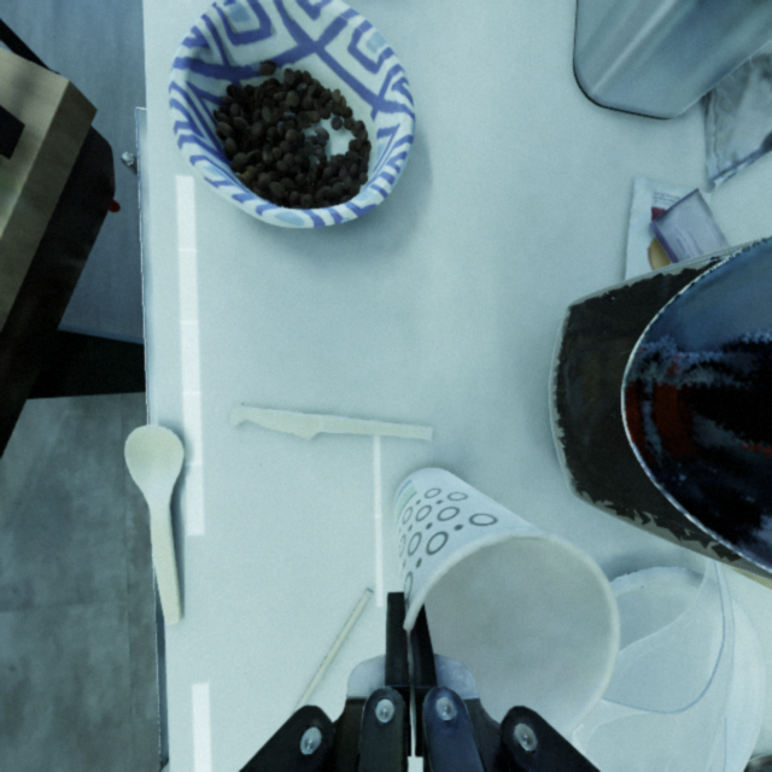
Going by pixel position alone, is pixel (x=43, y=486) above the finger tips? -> Yes
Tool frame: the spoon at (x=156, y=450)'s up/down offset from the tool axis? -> 0.049 m up
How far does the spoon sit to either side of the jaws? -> 0.173 m to the left
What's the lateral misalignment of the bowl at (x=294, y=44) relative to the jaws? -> 0.070 m to the left
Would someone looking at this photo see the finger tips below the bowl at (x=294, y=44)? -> Yes
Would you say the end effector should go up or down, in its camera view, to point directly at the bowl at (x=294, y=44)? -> Up
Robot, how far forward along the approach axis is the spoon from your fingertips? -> 0.079 m
